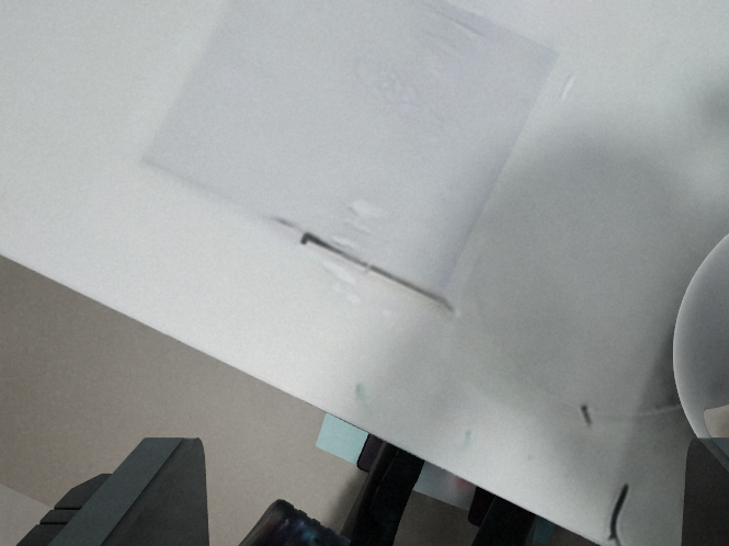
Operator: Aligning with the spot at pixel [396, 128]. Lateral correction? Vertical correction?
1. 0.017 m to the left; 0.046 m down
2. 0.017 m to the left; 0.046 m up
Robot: 2.
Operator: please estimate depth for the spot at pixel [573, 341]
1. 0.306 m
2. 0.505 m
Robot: 2.
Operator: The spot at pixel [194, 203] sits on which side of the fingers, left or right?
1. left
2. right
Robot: 1.
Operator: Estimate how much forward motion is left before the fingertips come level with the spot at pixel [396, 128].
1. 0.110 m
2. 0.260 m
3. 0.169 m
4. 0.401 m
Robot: 4.
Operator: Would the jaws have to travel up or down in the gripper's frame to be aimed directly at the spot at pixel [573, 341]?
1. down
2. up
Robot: 1.
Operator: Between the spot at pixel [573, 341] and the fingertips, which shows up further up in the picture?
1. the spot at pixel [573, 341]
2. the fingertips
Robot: 1.
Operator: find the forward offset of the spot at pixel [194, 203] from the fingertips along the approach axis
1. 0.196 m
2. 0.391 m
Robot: 2.
